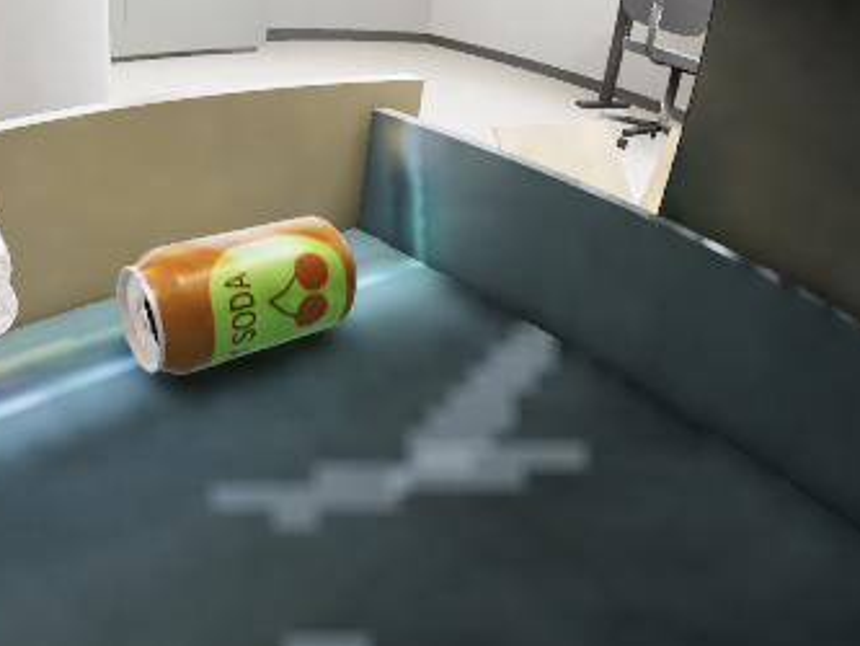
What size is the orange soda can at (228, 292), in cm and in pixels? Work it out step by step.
Actual size ≈ 12.8 cm
Edges: (124, 326), (350, 253)
Apparent size = √((350 − 124)² + (326 − 253)²) = 237 px
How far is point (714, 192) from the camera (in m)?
0.316
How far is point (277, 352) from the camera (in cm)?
35.6
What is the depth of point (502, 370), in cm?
36.5
